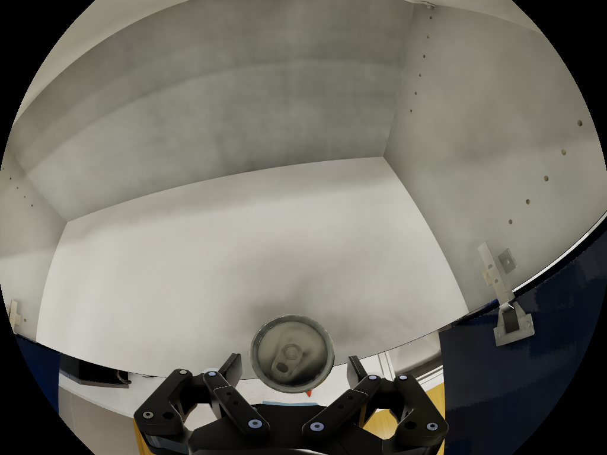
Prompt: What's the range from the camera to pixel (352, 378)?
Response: That's 122 millimetres.

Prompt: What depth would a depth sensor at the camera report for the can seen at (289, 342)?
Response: 123 millimetres from the camera.

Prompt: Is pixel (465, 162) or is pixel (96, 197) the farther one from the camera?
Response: Pixel (96, 197) is more distant.

